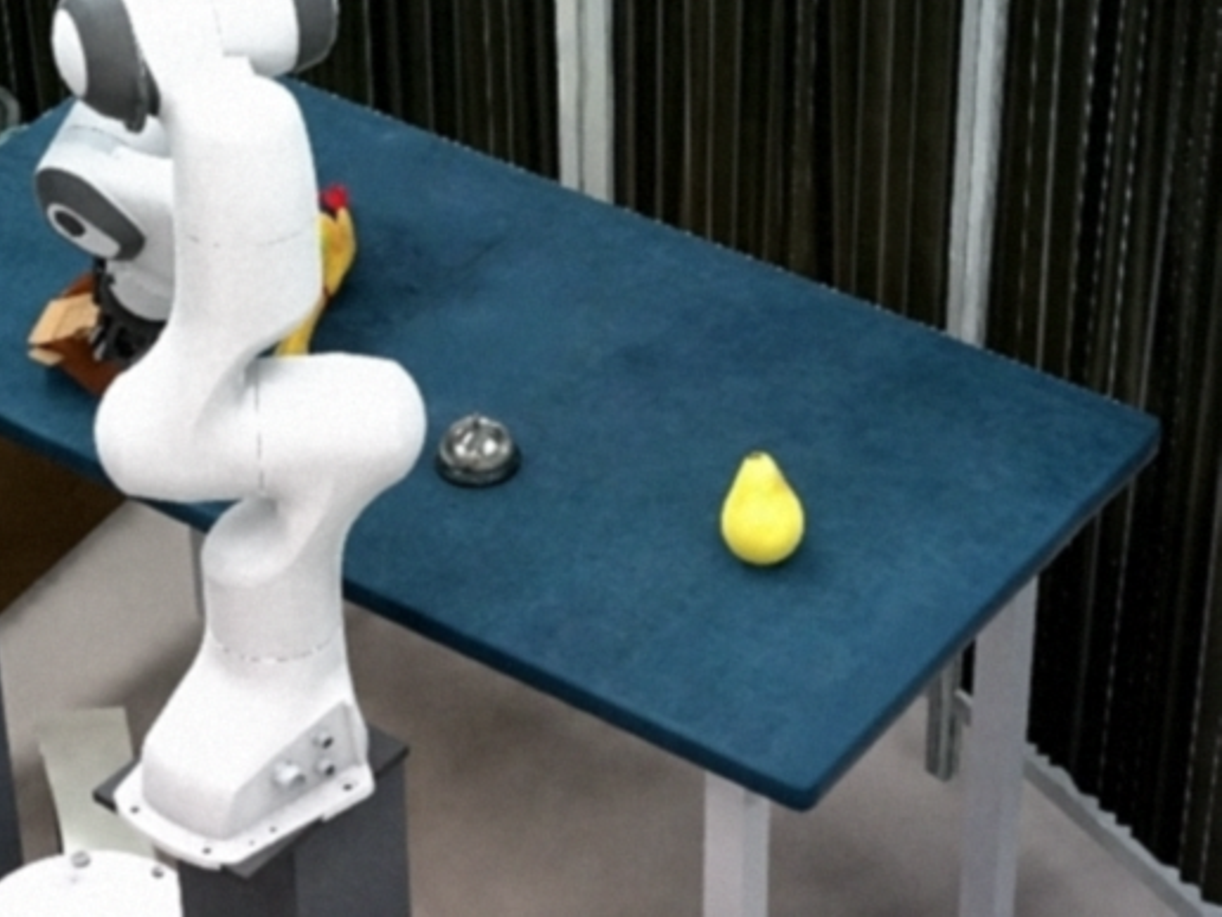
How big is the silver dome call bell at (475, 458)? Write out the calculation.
Physical span ≈ 7.0 cm
Edges: (451, 483), (505, 429)
Apparent span = √((505 − 451)² + (483 − 429)²) = 76 px
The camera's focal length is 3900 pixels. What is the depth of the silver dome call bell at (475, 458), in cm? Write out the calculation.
Distance = focal length × physical span / apparent span = 3900 × 7.0 / 76 = 359.2 cm
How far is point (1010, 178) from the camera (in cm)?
379.4
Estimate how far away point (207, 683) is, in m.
3.164
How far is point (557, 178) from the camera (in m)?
4.232
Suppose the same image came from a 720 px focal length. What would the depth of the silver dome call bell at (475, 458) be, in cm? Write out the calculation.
Distance = focal length × physical span / apparent span = 720 × 7.0 / 76 = 66.3 cm
